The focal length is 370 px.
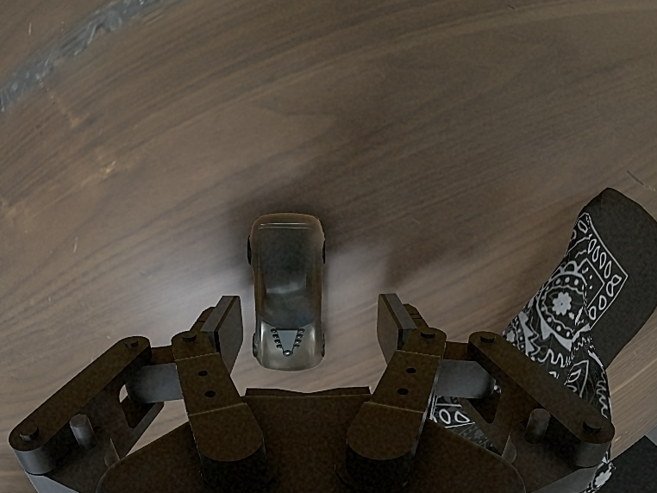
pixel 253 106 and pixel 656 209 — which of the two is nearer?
pixel 253 106

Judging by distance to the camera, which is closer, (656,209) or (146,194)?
(146,194)

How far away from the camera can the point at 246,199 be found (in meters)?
0.170

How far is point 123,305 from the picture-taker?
17.7 centimetres

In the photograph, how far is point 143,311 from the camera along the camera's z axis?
17.8 cm

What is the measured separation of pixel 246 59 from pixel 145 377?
141 millimetres

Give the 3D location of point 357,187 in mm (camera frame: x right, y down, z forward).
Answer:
(14, -28, 172)

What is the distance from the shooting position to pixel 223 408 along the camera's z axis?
6.8 cm

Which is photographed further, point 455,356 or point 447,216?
point 447,216

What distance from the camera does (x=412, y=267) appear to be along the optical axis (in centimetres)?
18.3

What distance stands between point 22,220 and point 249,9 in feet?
0.562

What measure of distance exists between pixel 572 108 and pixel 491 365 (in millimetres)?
165

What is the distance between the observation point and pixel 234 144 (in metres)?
0.163

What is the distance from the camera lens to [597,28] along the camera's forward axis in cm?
15.8

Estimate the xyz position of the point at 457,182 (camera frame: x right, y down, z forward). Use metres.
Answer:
(0.064, -0.032, 0.174)

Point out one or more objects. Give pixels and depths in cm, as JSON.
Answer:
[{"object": "toy car", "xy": [287, 265], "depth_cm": 15.6}]

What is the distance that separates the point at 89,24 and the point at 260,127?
0.117m

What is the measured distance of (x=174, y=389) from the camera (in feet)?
0.339
